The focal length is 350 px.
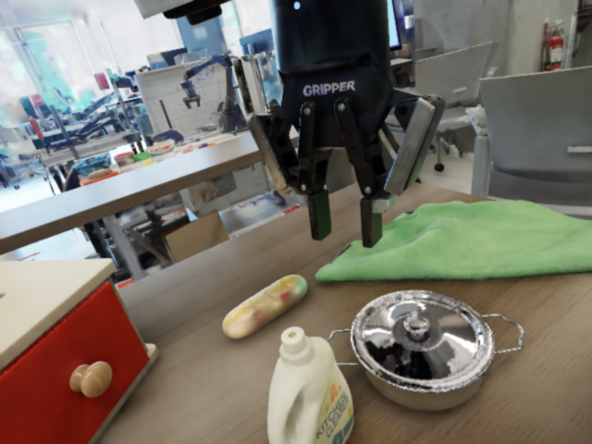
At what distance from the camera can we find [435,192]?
0.539m

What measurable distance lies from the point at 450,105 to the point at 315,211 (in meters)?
1.796

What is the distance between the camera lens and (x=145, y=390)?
0.302 metres

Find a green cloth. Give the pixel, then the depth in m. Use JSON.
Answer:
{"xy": [458, 248], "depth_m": 0.377}

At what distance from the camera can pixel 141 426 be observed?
0.888ft

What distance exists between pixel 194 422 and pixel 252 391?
47mm

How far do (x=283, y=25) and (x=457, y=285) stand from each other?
0.920 feet

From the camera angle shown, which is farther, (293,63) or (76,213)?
(76,213)

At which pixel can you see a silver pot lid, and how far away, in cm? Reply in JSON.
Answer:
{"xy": [433, 352], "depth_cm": 24.0}

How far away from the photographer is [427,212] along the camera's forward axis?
448 millimetres

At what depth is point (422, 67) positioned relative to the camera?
166.5 centimetres

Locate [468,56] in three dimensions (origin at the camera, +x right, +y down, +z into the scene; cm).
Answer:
(84.9, -81.2, 171.0)

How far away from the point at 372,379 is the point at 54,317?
0.228 metres

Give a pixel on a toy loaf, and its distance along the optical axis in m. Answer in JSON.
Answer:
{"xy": [235, 327], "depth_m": 0.327}

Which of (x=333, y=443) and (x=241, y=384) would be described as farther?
(x=241, y=384)

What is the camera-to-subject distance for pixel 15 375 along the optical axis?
0.212 meters

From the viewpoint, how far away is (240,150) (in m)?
0.492

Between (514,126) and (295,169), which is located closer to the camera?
(295,169)

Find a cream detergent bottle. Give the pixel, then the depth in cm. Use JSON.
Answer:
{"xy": [299, 415], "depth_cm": 20.0}

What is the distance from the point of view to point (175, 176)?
43.4 centimetres

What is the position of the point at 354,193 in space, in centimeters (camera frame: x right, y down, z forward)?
(10.1, -4.9, 59.9)
